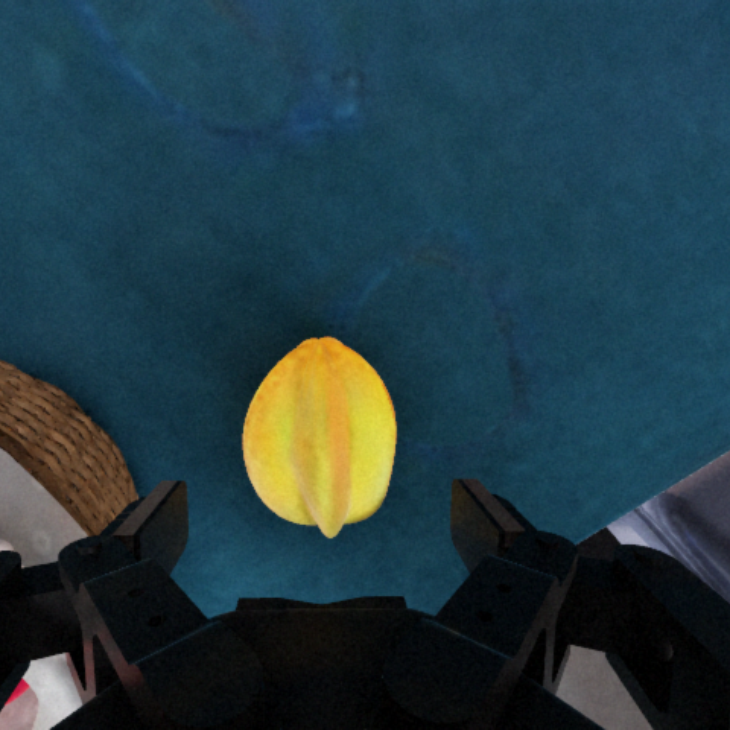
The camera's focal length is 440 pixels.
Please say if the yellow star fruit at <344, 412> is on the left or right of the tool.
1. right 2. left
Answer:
1
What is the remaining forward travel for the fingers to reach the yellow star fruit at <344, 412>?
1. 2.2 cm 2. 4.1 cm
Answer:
2
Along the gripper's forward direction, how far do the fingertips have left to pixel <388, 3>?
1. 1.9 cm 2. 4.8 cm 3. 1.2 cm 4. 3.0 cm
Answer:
2
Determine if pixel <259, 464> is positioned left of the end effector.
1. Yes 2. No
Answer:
1
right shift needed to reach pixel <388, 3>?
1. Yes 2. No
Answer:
1
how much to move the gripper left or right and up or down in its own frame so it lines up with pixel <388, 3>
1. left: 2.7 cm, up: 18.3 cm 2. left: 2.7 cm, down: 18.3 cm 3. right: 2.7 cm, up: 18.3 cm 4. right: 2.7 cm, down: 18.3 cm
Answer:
3
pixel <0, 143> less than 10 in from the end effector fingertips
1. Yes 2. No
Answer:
1
